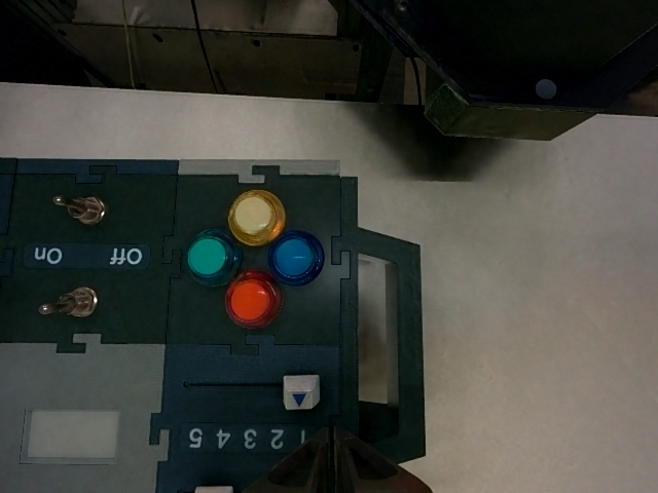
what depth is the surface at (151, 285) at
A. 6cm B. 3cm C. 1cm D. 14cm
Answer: D
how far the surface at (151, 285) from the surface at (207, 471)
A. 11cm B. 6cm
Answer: A
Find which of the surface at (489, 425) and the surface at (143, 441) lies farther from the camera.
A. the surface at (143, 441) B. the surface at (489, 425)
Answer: B
